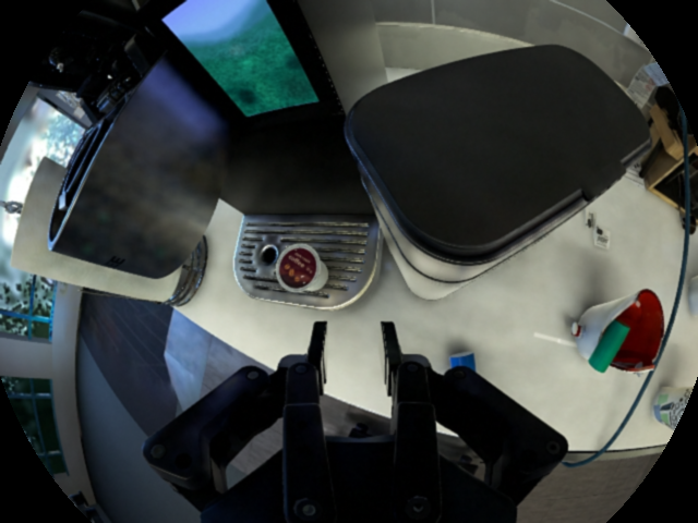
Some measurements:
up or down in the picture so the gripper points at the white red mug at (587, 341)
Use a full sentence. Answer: In this camera frame, the fingers aim at the white red mug at (587, 341) once they move down.
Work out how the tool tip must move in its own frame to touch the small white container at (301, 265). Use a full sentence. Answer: To land the fingertips on the small white container at (301, 265), translate the gripper 5 cm left, 0 cm up and 12 cm forward.
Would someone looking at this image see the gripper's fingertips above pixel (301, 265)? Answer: No.
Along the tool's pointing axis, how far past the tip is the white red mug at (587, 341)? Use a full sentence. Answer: The fingertips would draw level with the white red mug at (587, 341) after a forward move of 5 cm.
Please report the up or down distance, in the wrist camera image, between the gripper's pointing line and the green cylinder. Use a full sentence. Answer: In the gripper's frame, the green cylinder's up/down displacement from the approach line is 7 cm down.
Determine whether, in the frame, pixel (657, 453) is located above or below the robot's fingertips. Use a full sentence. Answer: In the frame, pixel (657, 453) is below the robot's fingertips.
